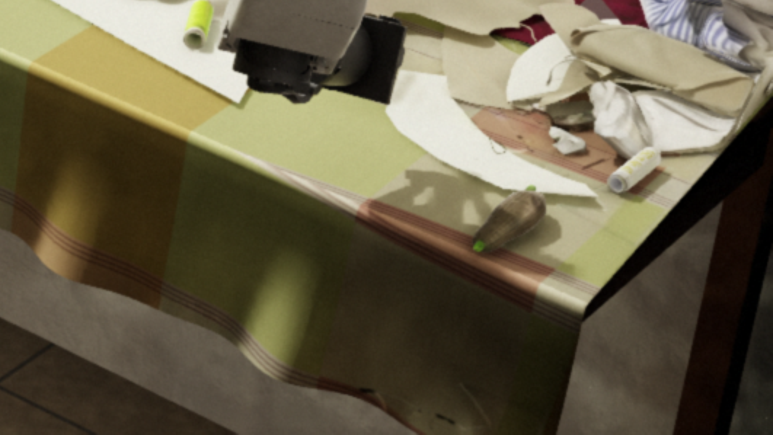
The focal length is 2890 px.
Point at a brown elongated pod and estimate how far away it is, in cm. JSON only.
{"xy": [495, 229], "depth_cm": 236.8}
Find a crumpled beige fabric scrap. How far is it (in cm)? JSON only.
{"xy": [658, 51], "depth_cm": 262.8}
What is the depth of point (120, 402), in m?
3.401
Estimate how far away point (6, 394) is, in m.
3.388
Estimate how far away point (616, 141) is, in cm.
251.1
